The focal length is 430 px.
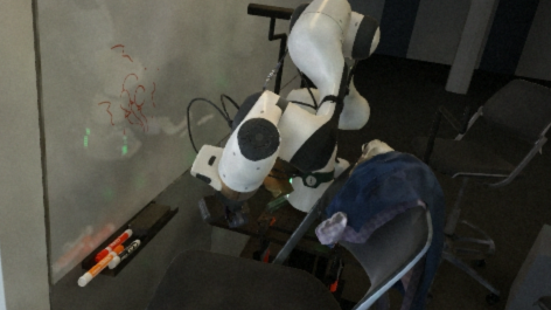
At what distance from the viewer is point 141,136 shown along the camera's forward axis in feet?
3.349

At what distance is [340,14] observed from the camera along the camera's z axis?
0.889m

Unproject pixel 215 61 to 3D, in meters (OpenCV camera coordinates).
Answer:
(-0.200, -0.310, 1.405)

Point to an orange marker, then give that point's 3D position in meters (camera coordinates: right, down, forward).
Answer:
(91, 275), at (-0.373, 0.244, 0.848)

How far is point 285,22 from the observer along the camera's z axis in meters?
2.341

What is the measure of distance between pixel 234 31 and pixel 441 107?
75.1cm

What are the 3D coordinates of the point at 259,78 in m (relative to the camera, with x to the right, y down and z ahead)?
(-0.077, -0.365, 2.052)

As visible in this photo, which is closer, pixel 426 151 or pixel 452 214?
pixel 426 151

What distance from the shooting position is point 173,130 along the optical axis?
3.922ft

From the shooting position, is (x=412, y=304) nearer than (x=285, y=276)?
Yes

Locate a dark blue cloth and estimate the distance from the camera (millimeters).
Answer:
(395, 174), 868 millimeters

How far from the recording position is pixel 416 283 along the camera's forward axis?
34.22 inches

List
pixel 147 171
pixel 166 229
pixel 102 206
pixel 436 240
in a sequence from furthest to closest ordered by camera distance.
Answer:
pixel 166 229 → pixel 147 171 → pixel 102 206 → pixel 436 240

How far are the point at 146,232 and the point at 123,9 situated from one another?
50.4 cm

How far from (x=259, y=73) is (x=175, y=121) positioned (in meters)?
0.904

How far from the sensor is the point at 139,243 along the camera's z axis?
0.972 metres

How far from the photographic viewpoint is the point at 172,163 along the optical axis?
1.238m

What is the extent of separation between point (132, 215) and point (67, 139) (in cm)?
36.4

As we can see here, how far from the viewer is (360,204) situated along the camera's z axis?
90.9 cm
